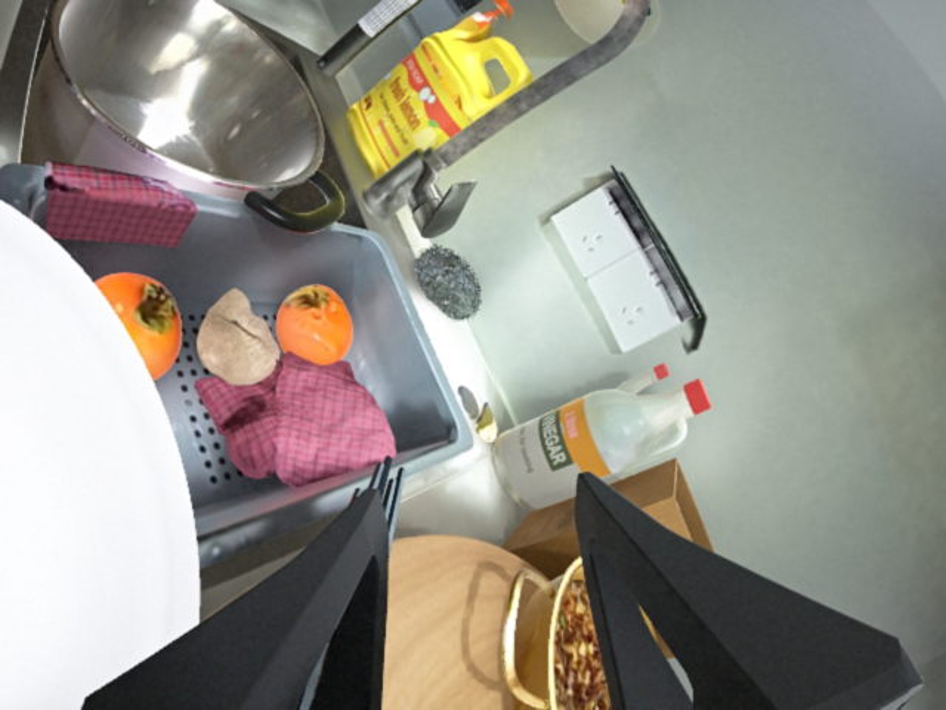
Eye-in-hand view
Input: Exercise: find the lateral displacement from the fingertips to the orange persimmon at (300, 327). (in centimeters) Number only. Use signs: + is right.
Output: -14.0
Input: Check the distance from my fingertips to the pink checked cloth at (339, 437). (in centimeters) Number only.
Output: 30.8
Input: fingertips to the orange persimmon at (300, 327), forward component along the gripper's axis only in centimeters? Number only.
Output: 29.6
Input: aligned with the grey steel wool scrubber at (454, 302) within 4 centimeters?
Output: no
Input: how much to nudge the hand left or right for the pink checked rag at (104, 191)
(in centimeters) Number only. Use signs: + is right.
Output: -22.0
Input: Based on the wrist camera, what up or down move of the end effector aligns it with the pink checked rag at (104, 191) in centimeters? Number only. Positive means up.
Output: 6.6
